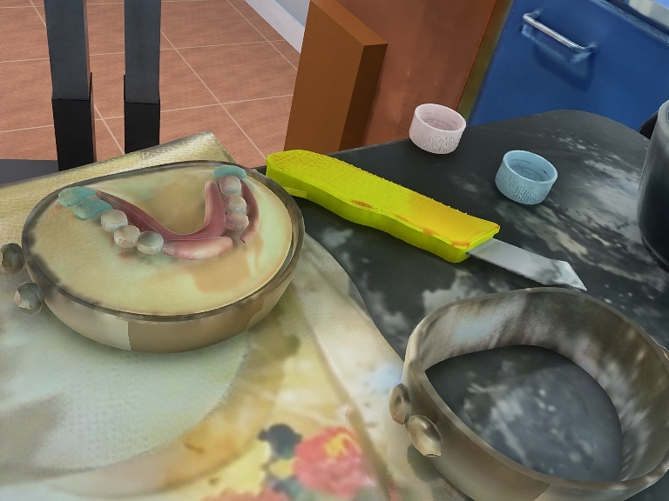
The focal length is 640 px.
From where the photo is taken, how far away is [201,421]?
0.220 m

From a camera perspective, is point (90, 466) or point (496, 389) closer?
point (90, 466)

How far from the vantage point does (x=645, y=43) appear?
2.522 ft

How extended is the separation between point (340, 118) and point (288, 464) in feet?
3.795

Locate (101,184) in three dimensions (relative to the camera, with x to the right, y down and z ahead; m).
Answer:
(-0.095, -0.027, 0.264)

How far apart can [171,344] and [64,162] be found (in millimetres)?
814

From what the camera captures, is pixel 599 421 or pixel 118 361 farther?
pixel 599 421

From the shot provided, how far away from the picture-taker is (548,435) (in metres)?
0.248

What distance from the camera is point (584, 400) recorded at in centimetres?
26.5

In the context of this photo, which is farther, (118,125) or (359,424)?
(118,125)

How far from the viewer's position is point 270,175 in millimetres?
327

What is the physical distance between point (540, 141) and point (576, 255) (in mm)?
113

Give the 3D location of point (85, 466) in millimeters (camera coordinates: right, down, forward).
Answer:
(-78, 67, 201)

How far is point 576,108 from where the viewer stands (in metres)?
0.868

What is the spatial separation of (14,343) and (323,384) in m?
0.112

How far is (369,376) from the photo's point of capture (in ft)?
0.822

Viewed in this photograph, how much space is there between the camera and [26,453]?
0.657ft
